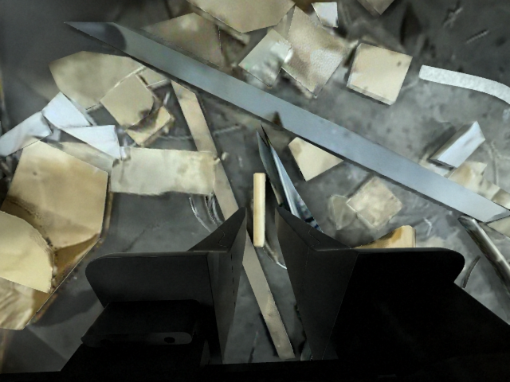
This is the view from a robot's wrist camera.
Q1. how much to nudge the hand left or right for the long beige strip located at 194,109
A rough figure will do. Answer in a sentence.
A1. Laterally, the long beige strip located at 194,109 lies away from the gripper tips by 5 centimeters to the left.

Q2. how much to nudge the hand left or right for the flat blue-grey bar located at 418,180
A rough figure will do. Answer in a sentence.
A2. Laterally, the flat blue-grey bar located at 418,180 lies away from the gripper tips by 15 centimeters to the right.

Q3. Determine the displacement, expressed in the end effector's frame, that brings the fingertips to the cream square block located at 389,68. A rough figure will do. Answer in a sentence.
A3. Using the gripper's own axes, the move from the fingertips to the cream square block located at 389,68 is 11 centimeters to the right, 10 centimeters up and 6 centimeters forward.

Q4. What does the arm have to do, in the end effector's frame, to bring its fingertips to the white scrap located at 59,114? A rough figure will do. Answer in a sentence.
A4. The fingertips will meet the white scrap located at 59,114 after a gripper-frame move of 16 centimeters to the left, 7 centimeters up and 5 centimeters forward.

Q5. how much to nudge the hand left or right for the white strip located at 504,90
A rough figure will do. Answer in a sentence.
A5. Laterally, the white strip located at 504,90 lies away from the gripper tips by 23 centimeters to the right.

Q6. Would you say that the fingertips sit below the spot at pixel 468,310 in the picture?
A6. No.

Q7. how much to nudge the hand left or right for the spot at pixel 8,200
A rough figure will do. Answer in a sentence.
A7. Laterally, the spot at pixel 8,200 lies away from the gripper tips by 22 centimeters to the left.

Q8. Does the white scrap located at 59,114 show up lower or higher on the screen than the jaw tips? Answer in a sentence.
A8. In the picture, the white scrap located at 59,114 appears higher than the jaw tips.

